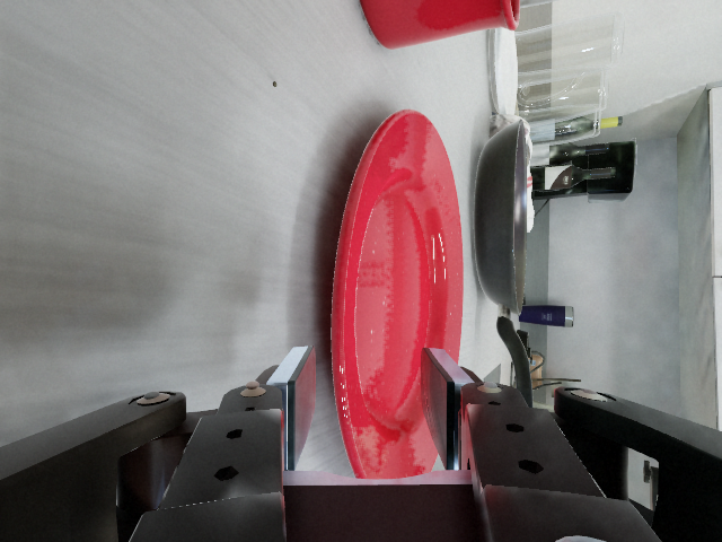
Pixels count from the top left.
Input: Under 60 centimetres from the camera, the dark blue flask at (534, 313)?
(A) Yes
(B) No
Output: B
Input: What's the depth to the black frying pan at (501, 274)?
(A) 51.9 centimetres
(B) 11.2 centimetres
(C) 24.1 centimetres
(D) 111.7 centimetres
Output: A
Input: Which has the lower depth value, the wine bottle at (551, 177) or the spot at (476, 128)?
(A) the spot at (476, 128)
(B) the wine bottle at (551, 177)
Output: A
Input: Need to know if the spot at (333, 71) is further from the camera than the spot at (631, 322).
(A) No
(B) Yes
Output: A
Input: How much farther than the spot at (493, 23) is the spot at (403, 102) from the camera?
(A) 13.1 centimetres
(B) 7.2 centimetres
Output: B
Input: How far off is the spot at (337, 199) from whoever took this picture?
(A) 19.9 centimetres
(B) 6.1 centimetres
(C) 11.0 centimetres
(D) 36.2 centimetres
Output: A
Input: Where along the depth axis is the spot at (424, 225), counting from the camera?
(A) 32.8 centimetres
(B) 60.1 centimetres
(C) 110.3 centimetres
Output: A
